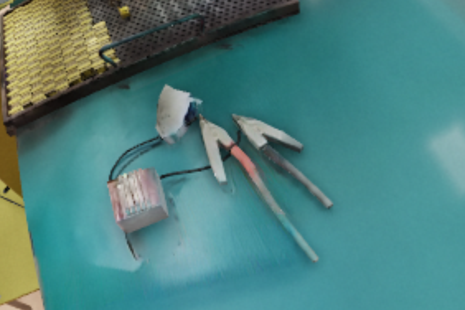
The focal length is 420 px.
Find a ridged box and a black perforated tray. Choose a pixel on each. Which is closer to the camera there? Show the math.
Ridged box: at (134, 208), depth ≈ 36.6 cm
Black perforated tray: at (157, 22), depth ≈ 51.9 cm
Depths: 36.6 < 51.9
Answer: ridged box
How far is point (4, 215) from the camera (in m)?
0.997
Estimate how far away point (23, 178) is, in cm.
44.7
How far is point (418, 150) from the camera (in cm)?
38.1
